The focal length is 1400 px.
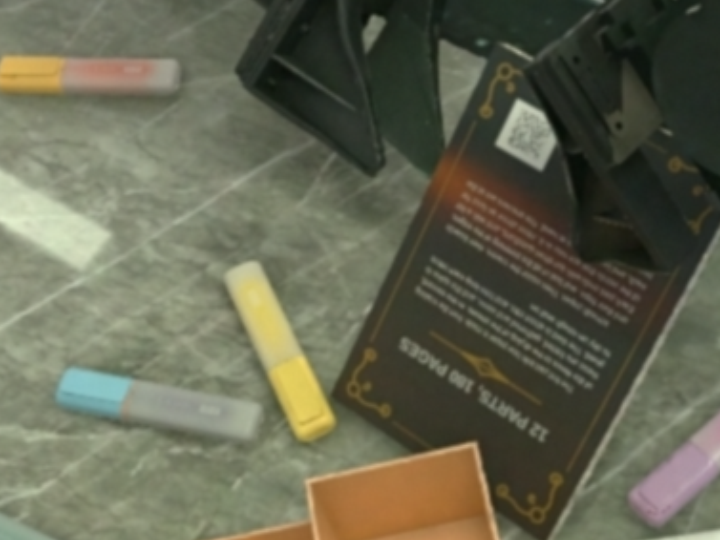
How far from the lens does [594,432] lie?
2.247 feet

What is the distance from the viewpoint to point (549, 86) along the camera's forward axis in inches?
20.80

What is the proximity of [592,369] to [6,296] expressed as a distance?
0.362 metres

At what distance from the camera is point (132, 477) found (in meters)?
0.767

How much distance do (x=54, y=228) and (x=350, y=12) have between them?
266 millimetres

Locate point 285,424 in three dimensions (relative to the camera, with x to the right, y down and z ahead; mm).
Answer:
(-41, 85, 770)

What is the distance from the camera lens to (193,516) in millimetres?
749

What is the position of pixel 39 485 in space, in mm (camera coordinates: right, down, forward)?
(-177, 119, 773)

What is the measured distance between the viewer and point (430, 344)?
2.398 ft

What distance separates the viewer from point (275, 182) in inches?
33.72

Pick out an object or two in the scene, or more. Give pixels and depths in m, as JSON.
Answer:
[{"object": "yellow highlighter", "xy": [256, 296], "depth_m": 0.797}]

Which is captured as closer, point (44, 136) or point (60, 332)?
point (60, 332)

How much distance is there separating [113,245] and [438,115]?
0.220 m

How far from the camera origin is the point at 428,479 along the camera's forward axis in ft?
2.203

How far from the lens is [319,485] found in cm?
65.6

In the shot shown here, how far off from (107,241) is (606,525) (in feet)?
1.135
